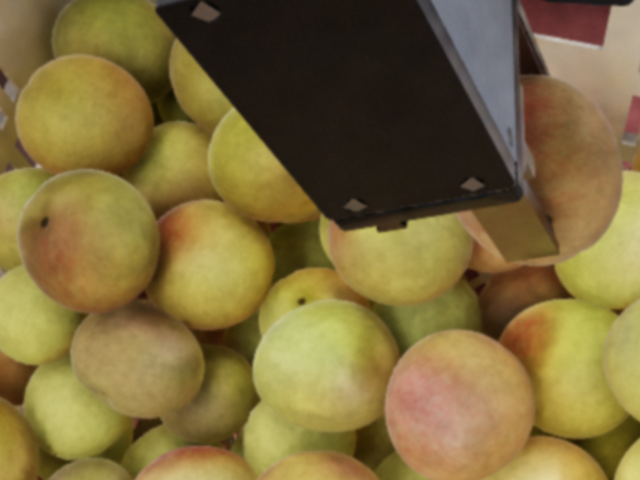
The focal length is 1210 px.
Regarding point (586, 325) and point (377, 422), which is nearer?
point (586, 325)

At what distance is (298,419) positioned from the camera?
448mm

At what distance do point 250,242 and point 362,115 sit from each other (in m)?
0.254

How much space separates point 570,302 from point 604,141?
0.371 feet

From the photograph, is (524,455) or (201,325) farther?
(201,325)

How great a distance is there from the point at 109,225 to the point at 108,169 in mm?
62

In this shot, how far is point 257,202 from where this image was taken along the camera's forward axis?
480 millimetres

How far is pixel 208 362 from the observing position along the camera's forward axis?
503 millimetres

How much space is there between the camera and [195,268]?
1.556 ft

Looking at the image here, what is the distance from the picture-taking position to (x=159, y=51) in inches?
20.84

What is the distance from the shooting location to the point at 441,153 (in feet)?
0.799

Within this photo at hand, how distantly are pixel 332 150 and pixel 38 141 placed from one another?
0.889ft

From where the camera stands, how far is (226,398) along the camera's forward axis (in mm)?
500

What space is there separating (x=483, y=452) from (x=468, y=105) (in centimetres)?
21.4

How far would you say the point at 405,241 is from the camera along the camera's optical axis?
433mm

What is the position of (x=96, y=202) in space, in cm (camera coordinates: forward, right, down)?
(44.8, -8.2, -1.4)

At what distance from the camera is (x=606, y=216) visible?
14.07 inches

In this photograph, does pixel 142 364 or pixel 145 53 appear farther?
pixel 145 53

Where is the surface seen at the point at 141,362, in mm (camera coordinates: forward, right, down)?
(464, -68, 47)

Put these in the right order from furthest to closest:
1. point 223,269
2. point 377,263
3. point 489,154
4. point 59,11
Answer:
point 59,11
point 223,269
point 377,263
point 489,154

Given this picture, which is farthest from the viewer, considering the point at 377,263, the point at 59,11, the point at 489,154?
the point at 59,11

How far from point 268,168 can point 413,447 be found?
0.409 feet

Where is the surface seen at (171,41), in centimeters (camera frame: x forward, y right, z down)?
(53.6, -6.5, -8.8)
